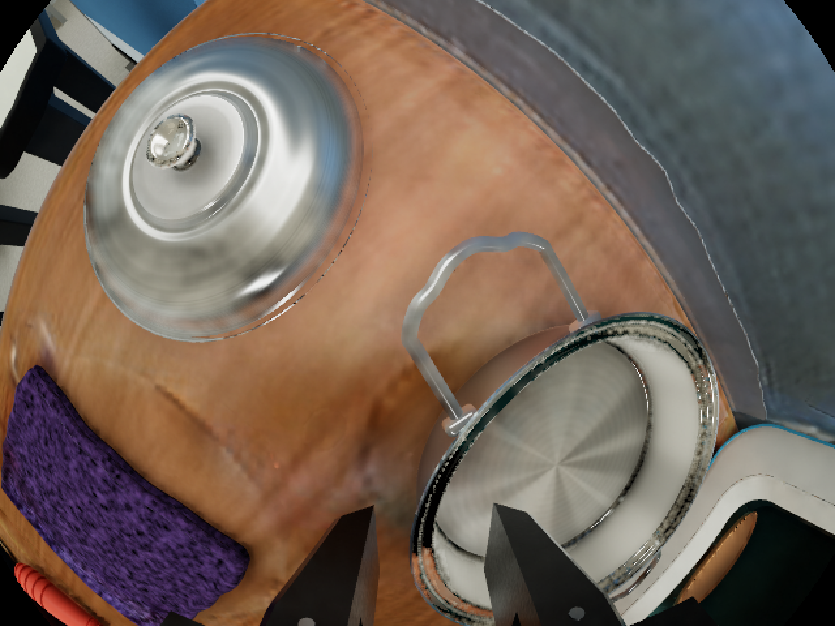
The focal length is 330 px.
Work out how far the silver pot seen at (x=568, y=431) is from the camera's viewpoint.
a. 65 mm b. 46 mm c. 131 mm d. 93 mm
d
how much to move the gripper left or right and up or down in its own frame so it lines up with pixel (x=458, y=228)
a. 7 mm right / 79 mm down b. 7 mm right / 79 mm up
b
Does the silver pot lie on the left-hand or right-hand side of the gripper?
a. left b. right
b
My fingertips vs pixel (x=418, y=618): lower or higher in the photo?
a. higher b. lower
a
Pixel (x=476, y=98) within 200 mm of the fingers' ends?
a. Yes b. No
a
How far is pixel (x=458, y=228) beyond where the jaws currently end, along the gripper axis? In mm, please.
18 mm
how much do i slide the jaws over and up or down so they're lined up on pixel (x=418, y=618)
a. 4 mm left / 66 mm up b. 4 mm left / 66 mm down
b
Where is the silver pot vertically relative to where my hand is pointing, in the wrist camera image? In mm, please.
19 mm up
